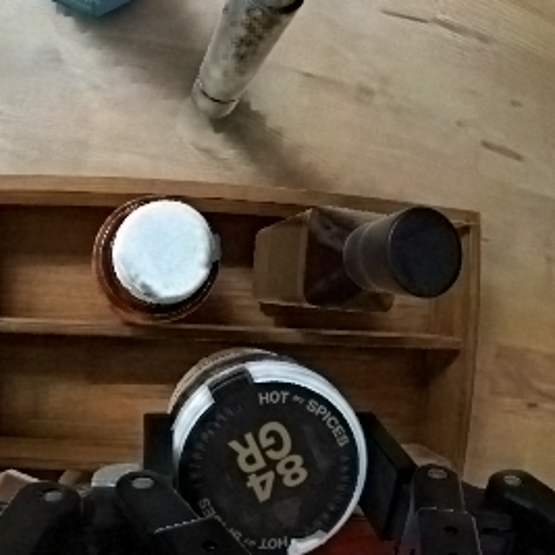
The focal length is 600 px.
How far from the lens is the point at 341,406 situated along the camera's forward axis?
0.150m

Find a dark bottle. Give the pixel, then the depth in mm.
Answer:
(316, 273), 223 mm

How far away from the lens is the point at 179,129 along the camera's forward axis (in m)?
0.316

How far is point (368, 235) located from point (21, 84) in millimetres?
216

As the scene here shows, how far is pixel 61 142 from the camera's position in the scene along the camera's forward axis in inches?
11.76

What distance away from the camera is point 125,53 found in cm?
30.9

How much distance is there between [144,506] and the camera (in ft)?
0.355

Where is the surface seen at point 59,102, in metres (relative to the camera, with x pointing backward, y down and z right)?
(-0.299, -0.097, -0.114)

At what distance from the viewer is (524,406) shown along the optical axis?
1.228ft

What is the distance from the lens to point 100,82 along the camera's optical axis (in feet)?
1.001

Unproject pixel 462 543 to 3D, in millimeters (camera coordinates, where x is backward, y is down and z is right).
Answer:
(-99, 47, 36)

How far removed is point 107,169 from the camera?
1.001ft

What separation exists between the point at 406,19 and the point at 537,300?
0.197 m
